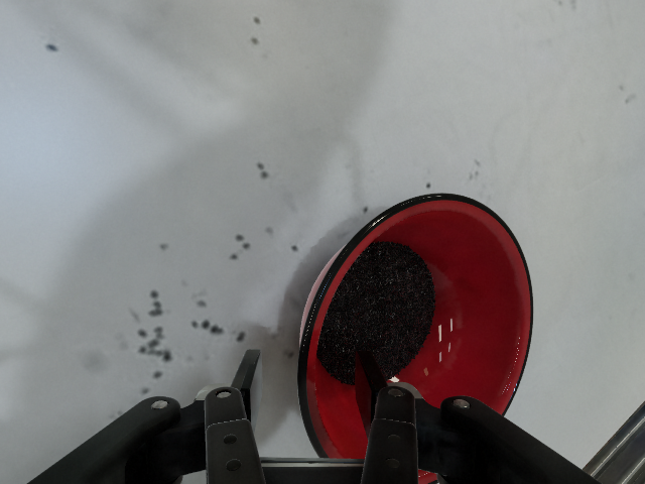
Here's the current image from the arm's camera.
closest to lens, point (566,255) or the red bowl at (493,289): the red bowl at (493,289)
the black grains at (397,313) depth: 24.2cm
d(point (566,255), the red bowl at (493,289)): 16.3cm
